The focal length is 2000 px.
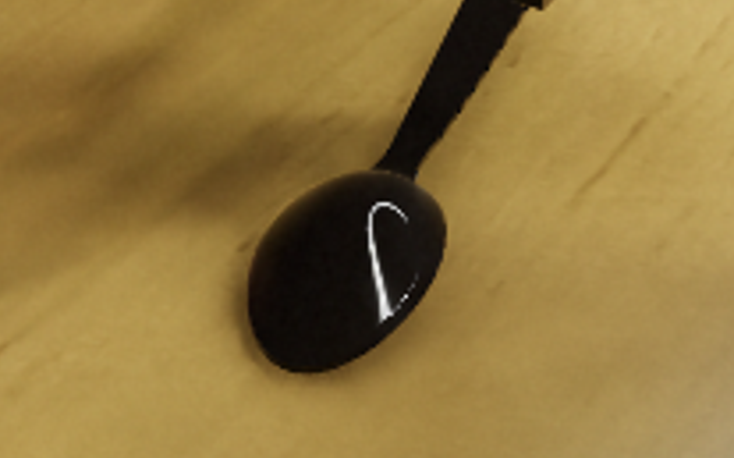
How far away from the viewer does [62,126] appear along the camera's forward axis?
404 mm

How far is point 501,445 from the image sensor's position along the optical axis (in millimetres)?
332

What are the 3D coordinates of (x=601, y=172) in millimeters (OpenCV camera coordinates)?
(46, -11, 395)

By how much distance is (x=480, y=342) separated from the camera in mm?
353

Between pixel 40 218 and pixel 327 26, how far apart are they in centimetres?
9.0

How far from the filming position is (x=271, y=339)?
34.6cm

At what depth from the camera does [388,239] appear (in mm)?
356

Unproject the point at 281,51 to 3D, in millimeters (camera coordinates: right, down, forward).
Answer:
(-18, -38, 428)

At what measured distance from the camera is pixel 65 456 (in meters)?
0.33

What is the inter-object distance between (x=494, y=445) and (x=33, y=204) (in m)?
0.11

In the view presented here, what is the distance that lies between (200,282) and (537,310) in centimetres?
6.1

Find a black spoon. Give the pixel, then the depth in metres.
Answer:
(359,275), 0.351 metres

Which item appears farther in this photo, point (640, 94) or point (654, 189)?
point (640, 94)

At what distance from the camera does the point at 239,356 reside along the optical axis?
1.143ft

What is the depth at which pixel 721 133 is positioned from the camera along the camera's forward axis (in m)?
0.41

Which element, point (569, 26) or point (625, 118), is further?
point (569, 26)

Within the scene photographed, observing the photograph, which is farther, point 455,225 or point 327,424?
point 455,225

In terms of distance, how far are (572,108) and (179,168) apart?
8.2 cm
